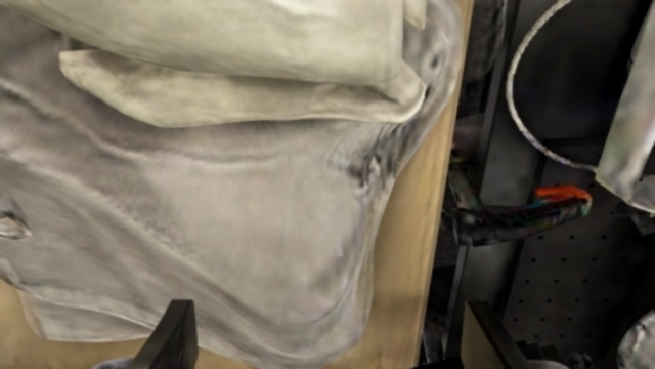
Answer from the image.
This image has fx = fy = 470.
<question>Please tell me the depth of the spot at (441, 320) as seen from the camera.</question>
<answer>Estimated at 20 in.</answer>
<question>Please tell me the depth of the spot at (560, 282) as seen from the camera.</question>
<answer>Estimated at 16 in.</answer>
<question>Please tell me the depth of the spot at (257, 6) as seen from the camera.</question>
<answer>Estimated at 4 in.</answer>
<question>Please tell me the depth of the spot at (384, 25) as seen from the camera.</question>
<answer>Estimated at 5 in.</answer>
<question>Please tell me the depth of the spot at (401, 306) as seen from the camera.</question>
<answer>Estimated at 11 in.</answer>
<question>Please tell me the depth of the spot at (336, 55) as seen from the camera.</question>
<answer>Estimated at 5 in.</answer>
